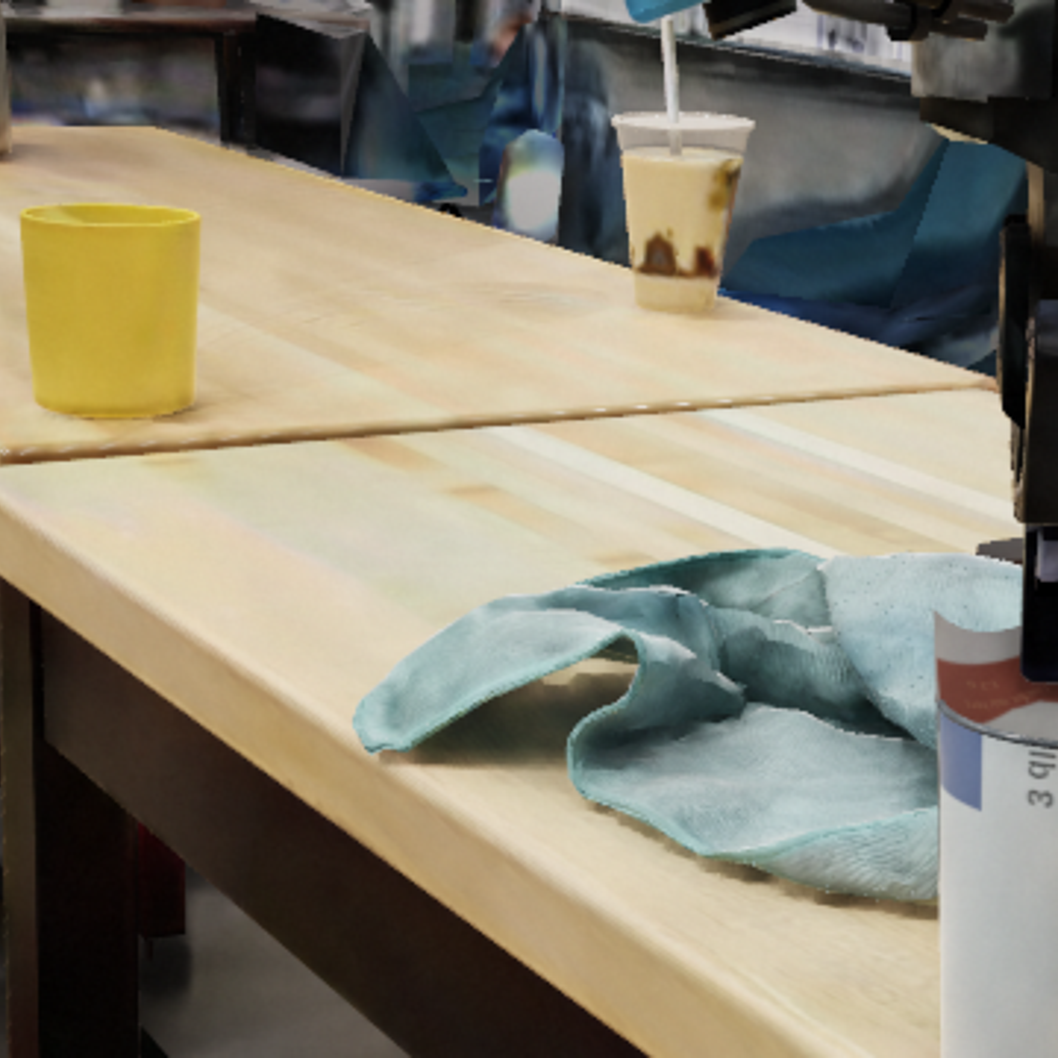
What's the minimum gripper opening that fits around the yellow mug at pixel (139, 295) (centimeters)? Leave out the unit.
8
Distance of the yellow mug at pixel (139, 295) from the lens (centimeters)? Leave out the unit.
134
